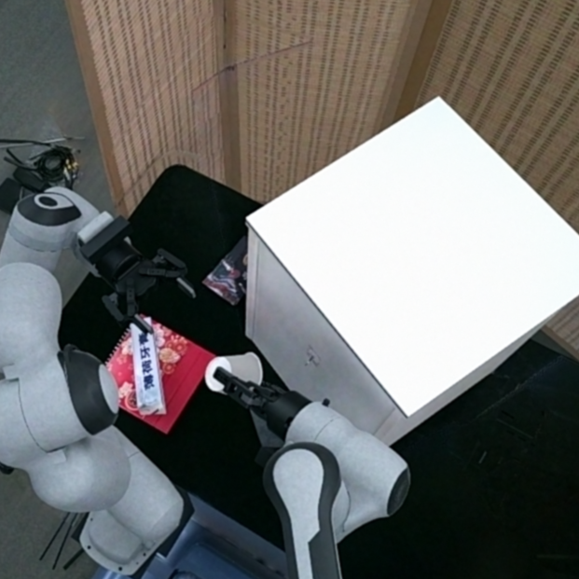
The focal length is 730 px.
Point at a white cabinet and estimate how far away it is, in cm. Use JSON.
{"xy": [350, 266], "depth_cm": 113.7}
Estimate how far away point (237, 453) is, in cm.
161.1
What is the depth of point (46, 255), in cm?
122.9
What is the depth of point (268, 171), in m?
2.399
